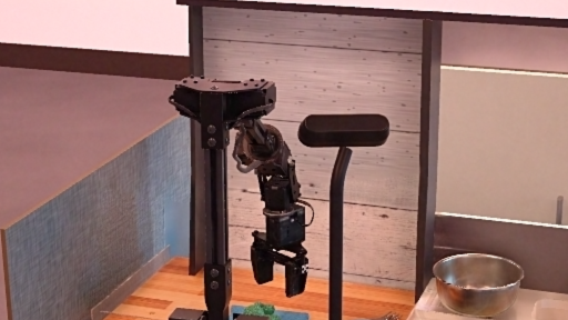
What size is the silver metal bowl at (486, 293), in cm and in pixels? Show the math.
Physical size ≈ 10.8 cm
Edges: (435, 285), (520, 285)
Apparent size = 520 - 435 = 85 px
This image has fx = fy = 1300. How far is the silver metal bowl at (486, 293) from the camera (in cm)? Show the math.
Distance from the camera = focal length · physical size / apparent size = 1300 · 10.8 / 85 = 165.2 cm
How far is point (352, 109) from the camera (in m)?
1.783
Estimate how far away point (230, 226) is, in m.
1.905
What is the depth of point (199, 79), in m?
1.404
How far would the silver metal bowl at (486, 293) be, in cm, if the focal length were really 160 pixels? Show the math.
Distance from the camera = focal length · physical size / apparent size = 160 · 10.8 / 85 = 20.3 cm
